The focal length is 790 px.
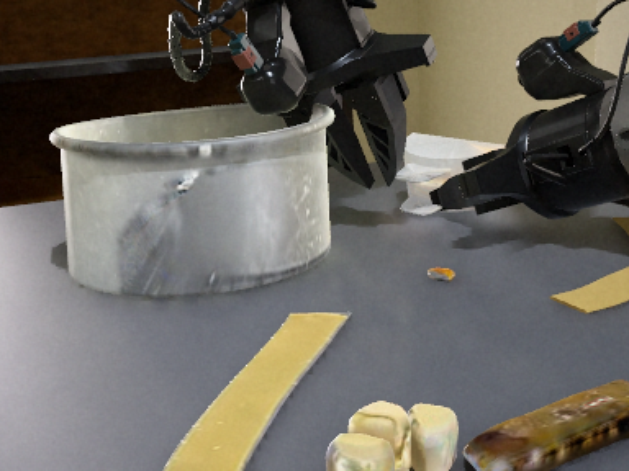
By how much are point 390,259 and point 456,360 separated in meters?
0.160

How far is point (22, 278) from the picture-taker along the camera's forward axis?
504 millimetres

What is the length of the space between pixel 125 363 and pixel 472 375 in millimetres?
157

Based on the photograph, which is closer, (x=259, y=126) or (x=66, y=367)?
(x=66, y=367)

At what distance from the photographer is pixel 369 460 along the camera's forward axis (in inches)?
9.48

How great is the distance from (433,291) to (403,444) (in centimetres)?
18.7

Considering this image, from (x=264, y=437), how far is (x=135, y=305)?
176 millimetres

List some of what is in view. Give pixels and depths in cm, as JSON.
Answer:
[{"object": "yellow dough strip", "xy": [266, 391], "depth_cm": 32.1}, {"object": "glossy brown slab", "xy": [552, 448], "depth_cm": 25.7}]

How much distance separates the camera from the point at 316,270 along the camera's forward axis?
1.595 ft

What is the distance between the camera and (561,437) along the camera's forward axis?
0.260 metres

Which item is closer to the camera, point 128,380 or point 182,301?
point 128,380

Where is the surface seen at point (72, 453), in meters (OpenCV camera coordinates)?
(-0.088, 0.080, 0.286)

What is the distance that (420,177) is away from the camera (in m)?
0.590

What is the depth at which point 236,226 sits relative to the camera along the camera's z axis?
0.445m

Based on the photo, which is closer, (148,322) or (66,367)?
(66,367)

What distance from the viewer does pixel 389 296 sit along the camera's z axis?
17.03 inches

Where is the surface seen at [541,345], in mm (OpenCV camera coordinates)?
(103, 50, 357)

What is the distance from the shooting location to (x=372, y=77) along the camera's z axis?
507 millimetres
